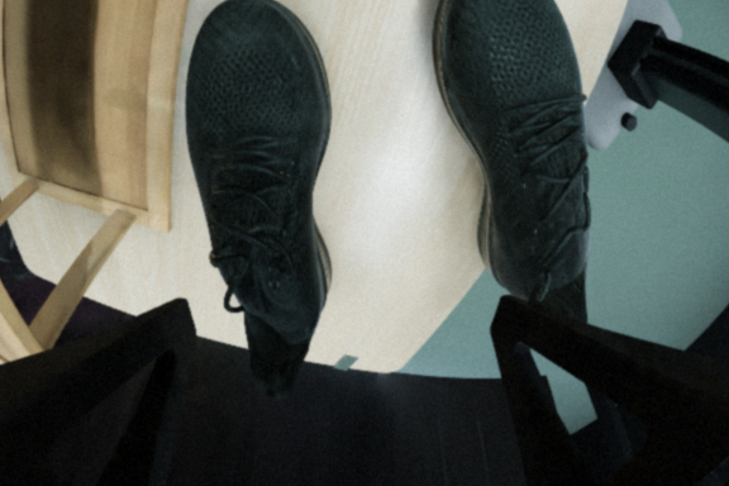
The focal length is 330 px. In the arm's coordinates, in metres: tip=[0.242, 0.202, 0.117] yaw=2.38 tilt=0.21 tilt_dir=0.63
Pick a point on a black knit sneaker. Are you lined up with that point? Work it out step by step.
Black knit sneaker: pixel (517, 119)
Spot straight below the gripper: (344, 116)
Error right in the image ≈ 0.095 m
Error up in the image ≈ 0.028 m
Image right, in the arm's axes = (cos(yaw), sin(yaw)) = (cos(2.38), sin(2.38)) = (-0.724, 0.690)
Image up, in the arm's axes = (-sin(yaw), cos(yaw)) = (-0.690, -0.724)
Move = error right * image right + error up * image up = 0.095 * (-0.724, 0.690) + 0.028 * (-0.690, -0.724) = (-0.088, 0.045) m
Target = tip + move = (0.242, 0.202) + (-0.088, 0.045) = (0.154, 0.247) m
Length of the move = sqrt((-0.088)^2 + 0.045^2) = 0.099 m
Lined up (within 0.02 m)? 0.099 >= 0.02, so no
